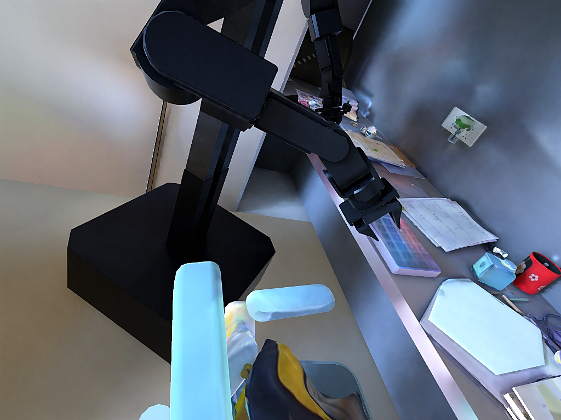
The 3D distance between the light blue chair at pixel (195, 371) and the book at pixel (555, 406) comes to 64 centimeters.
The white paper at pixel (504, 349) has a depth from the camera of 63 centimeters.
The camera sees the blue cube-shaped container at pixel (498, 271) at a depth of 81 centimeters.
